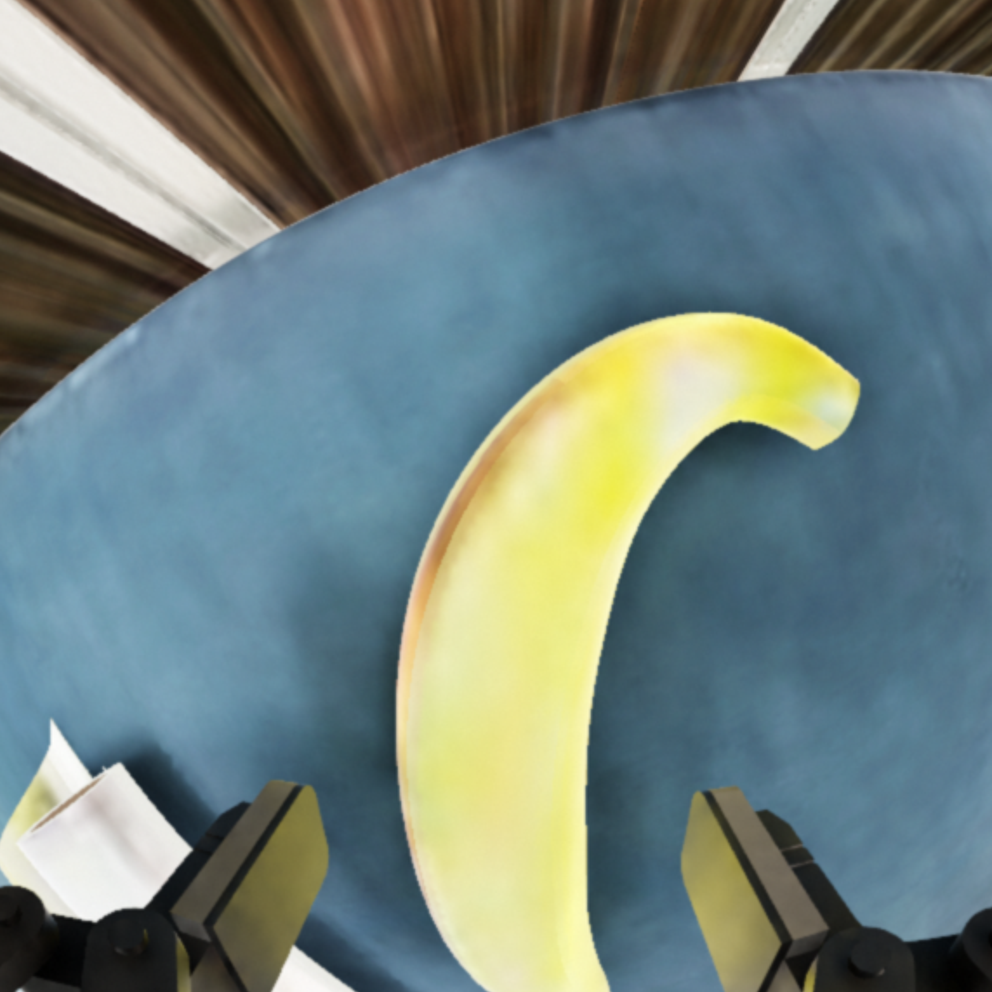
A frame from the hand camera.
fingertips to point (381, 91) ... left by 9 centimeters, up by 30 centimeters, forward by 21 centimeters
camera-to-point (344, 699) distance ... 10 centimeters
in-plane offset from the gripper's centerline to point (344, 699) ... left by 3 centimeters, up by 1 centimeter
